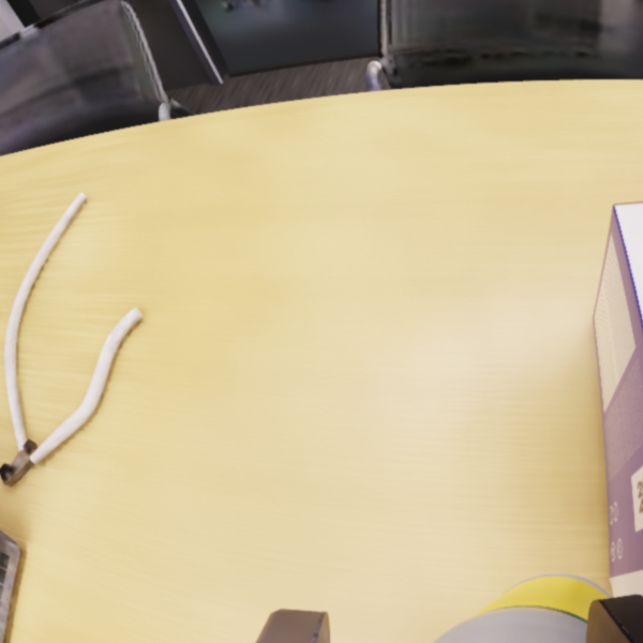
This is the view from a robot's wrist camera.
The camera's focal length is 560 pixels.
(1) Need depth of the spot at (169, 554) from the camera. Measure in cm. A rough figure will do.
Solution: Around 49 cm.
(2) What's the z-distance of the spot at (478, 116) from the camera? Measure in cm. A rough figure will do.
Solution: Around 64 cm.
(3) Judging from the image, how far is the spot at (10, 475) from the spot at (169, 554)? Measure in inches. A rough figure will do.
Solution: Around 10 in.
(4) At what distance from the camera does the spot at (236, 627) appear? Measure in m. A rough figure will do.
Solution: Around 0.44 m.
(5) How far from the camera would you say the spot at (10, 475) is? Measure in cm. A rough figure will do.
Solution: Around 58 cm.
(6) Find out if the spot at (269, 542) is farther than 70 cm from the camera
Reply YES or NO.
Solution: NO.
